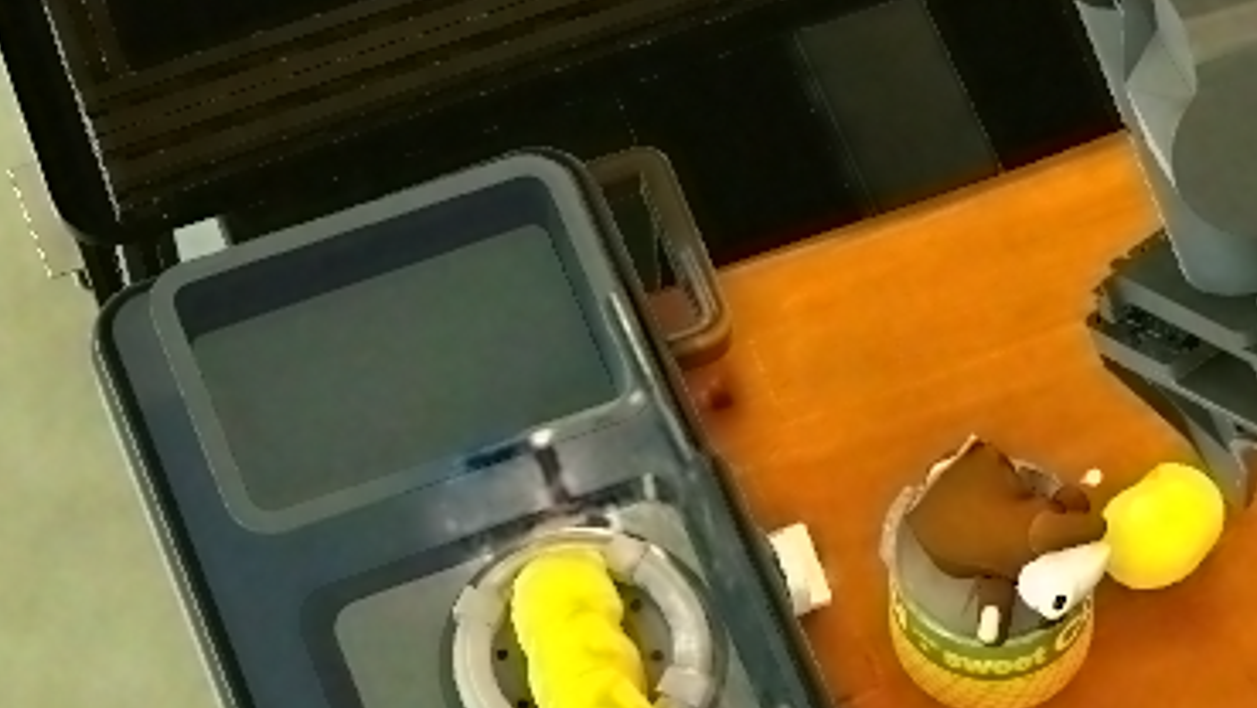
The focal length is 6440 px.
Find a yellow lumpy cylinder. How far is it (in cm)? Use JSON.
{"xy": [556, 607], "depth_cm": 204.7}
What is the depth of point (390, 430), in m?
2.14
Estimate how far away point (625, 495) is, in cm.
209.6
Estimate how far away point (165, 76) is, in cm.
223.1
